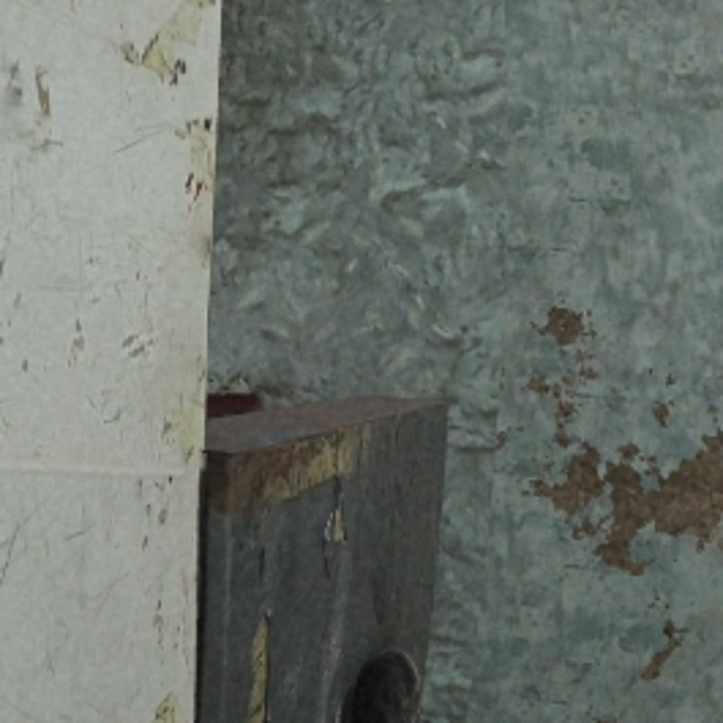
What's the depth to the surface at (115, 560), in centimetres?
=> 58.5 centimetres
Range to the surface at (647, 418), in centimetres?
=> 128.1 centimetres
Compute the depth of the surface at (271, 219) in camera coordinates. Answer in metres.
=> 1.492 metres
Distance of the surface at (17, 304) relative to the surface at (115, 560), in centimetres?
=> 20.7 centimetres
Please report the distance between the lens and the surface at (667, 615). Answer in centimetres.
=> 126.5 centimetres
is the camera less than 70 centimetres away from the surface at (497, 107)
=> no
